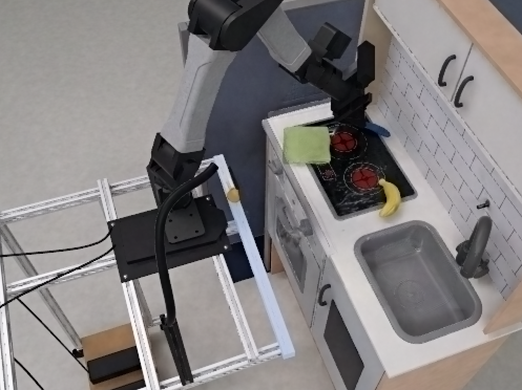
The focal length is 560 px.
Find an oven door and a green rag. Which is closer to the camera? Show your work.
Oven door: at (305, 276), depth ≈ 137.3 cm
Green rag: at (305, 152), depth ≈ 124.8 cm
Depths: 124.8 < 137.3
Closer to the camera: green rag
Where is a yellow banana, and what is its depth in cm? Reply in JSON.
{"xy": [394, 203], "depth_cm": 115.3}
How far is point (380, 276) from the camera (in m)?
1.173
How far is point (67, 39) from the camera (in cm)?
251.3
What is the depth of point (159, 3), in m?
2.690
